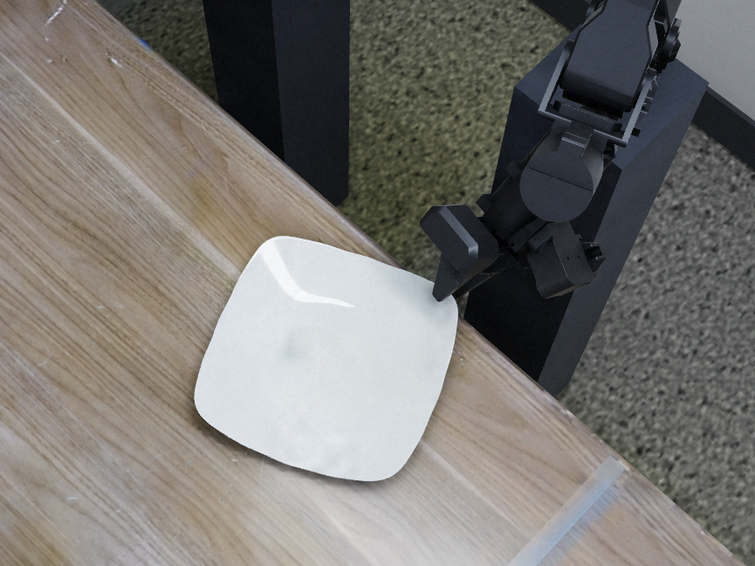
the white plate physical width = 211 millimeters
